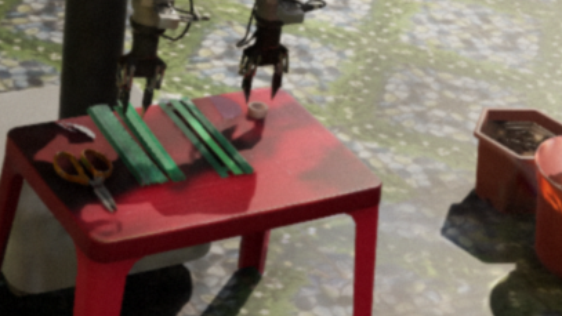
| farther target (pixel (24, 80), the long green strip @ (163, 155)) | Pixel (24, 80). |
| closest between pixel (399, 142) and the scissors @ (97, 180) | The scissors @ (97, 180). |
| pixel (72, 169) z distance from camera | 2.78 m. |
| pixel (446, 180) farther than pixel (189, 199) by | 1.21 m. |
